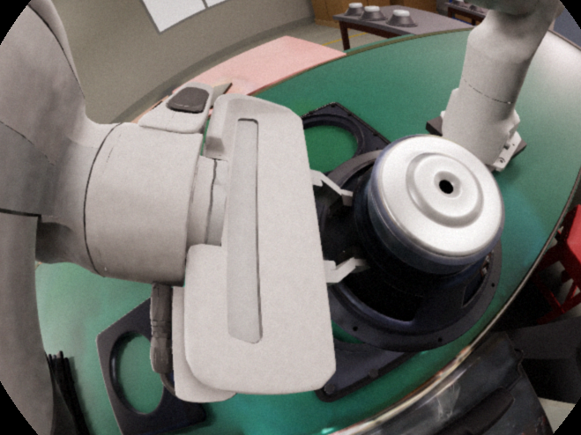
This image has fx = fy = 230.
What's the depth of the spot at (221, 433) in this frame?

Roughly 26.6 cm

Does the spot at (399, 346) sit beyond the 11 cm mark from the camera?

Yes

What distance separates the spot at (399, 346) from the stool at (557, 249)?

Roughly 96.1 cm

